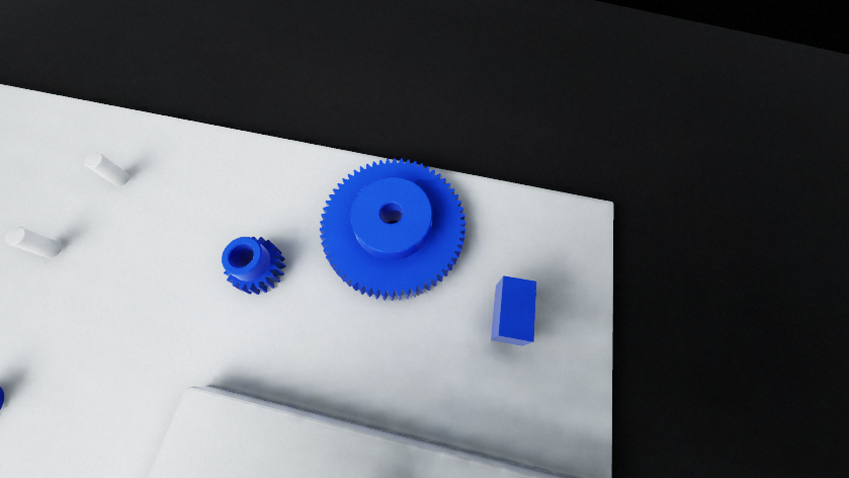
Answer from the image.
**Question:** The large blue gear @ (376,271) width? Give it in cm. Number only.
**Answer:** 6.2

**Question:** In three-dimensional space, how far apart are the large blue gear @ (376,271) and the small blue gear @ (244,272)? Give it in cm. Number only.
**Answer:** 5.0

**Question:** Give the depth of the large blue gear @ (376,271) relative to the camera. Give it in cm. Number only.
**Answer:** 16.4

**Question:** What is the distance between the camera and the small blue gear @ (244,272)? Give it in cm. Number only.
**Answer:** 15.3

